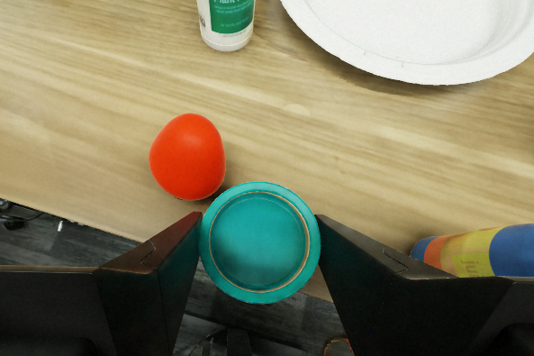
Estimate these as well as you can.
**Question:** Is the red rounded toy's width under 3 centimetres?
**Answer:** No.

